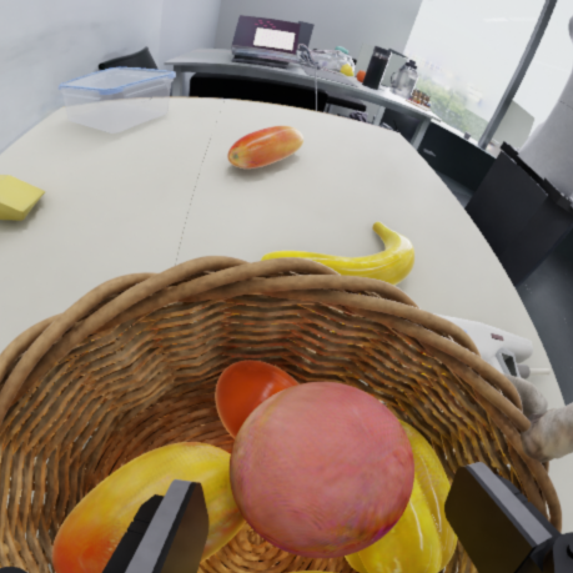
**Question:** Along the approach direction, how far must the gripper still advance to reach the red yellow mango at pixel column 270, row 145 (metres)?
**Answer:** 0.250 metres

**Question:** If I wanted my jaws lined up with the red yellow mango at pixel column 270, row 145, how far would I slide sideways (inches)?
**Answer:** Left 1.3 inches

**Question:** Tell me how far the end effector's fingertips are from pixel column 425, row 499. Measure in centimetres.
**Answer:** 5.3 centimetres

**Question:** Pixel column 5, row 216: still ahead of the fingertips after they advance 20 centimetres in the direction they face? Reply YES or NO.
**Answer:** NO

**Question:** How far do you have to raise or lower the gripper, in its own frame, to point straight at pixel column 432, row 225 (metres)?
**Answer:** Up 0.122 metres

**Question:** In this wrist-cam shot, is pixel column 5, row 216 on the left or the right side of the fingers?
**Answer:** Left

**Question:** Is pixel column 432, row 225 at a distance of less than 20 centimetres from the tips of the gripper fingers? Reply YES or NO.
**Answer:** NO

